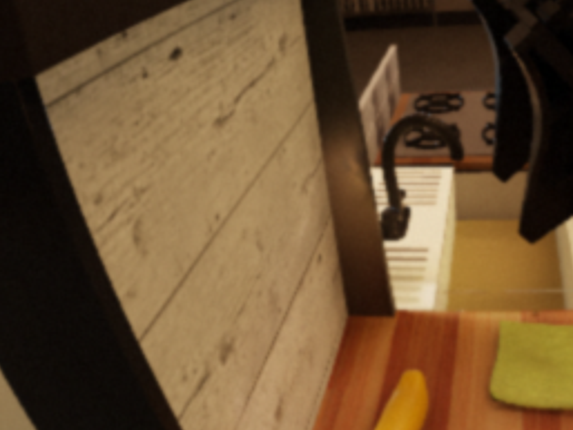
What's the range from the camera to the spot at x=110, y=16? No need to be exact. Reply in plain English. It's 17 centimeters away.
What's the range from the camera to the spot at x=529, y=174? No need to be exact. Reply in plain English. It's 28 centimeters away.
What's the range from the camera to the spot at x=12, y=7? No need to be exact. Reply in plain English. It's 14 centimeters away.
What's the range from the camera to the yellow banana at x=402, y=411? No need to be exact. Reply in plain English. It's 43 centimeters away.
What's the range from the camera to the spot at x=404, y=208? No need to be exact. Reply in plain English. It's 74 centimeters away.
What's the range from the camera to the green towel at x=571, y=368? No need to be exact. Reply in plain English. It's 45 centimeters away.
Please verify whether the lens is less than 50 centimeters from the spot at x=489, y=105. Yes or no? no
